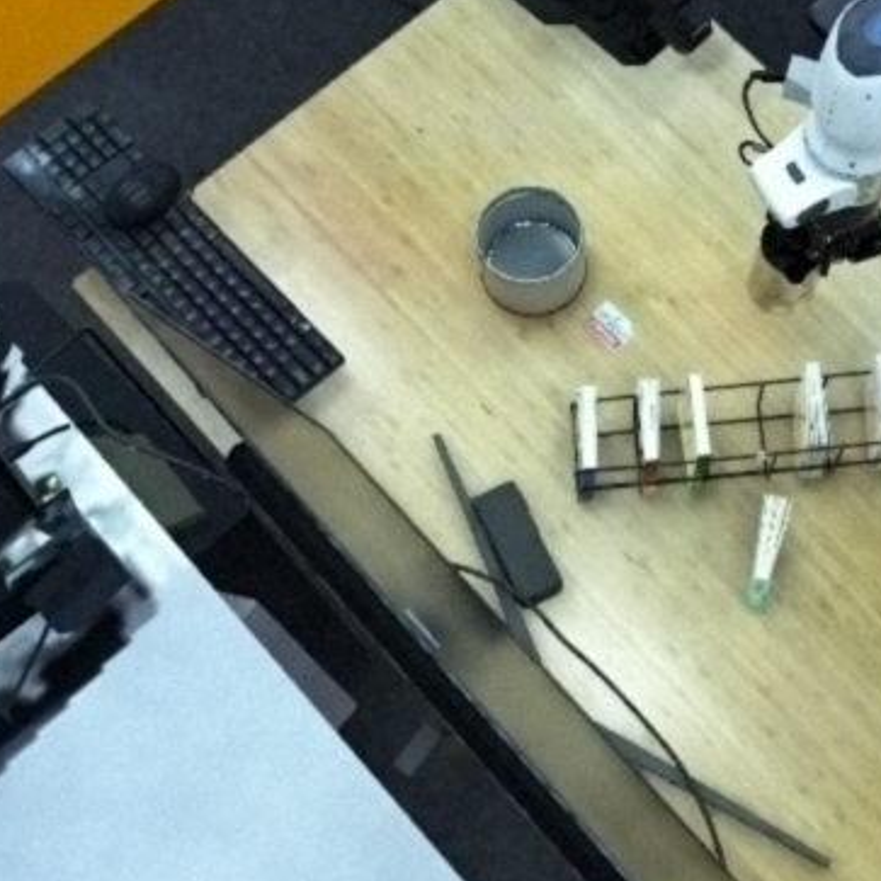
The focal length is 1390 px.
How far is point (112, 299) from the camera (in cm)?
154.1
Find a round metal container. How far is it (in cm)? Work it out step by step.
Position in the image: (535, 263)
Endpoints: (525, 184), (536, 317)
Size in the image = sqrt((536 - 525)^2 + (317 - 184)^2) = 133 px
Actual size ≈ 13.9 cm
Distance from the camera = focal length * actual size / size in the image = 1390 * 13.9 / 133 = 145.3 cm
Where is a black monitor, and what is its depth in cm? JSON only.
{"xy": [607, 836], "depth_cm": 92.7}
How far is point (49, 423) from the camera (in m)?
1.416
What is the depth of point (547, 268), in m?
1.517
